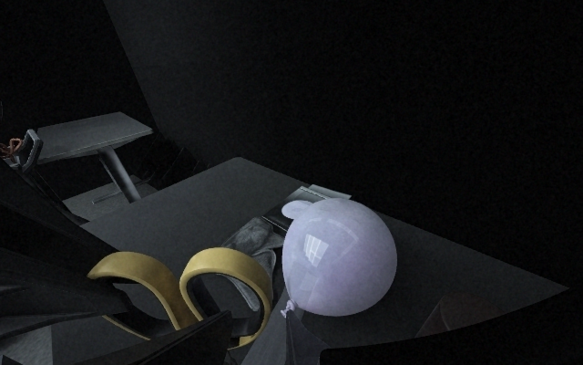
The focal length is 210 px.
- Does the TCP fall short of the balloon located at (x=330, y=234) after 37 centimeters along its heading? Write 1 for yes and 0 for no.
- 0
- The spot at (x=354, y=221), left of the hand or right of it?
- Right
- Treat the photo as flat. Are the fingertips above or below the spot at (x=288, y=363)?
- Above
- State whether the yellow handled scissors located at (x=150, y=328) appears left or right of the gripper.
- Left
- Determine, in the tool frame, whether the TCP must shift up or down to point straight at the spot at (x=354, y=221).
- Down
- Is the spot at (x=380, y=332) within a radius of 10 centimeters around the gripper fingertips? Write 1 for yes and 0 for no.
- 0
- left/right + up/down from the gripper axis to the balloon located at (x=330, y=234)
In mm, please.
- Right: 66 millimeters and down: 56 millimeters
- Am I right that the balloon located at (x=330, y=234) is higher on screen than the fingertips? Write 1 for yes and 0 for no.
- 1
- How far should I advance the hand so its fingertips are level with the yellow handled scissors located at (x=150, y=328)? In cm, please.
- Approximately 0.8 centimeters
